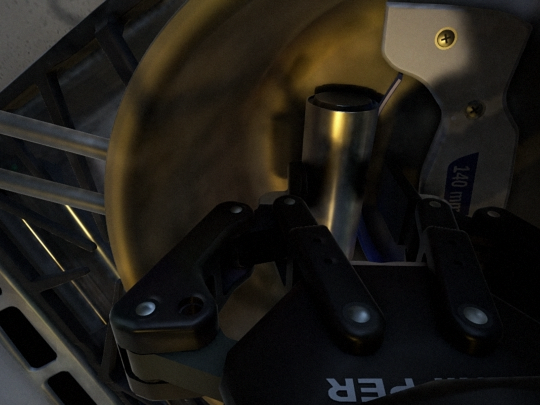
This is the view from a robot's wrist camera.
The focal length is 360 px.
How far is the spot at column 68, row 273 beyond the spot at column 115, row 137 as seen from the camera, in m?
0.238 meters.
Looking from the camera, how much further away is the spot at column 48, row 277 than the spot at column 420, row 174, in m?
0.182 meters.
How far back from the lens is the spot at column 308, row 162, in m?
0.156 meters.
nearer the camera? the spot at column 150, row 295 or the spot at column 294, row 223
The spot at column 150, row 295.
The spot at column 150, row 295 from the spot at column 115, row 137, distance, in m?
0.040 meters.
